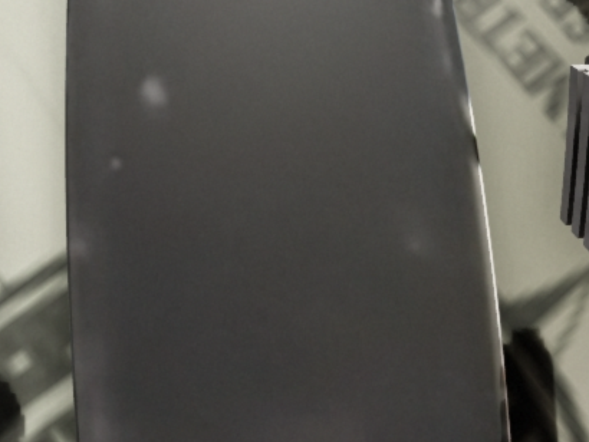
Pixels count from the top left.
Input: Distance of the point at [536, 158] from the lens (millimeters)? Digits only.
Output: 125
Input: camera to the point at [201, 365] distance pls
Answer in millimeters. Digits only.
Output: 112
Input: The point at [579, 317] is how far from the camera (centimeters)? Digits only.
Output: 12.0
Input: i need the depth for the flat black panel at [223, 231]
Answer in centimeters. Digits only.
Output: 11.6
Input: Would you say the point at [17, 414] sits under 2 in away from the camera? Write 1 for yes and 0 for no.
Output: 0
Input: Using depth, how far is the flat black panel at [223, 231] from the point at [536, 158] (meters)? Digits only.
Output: 0.055
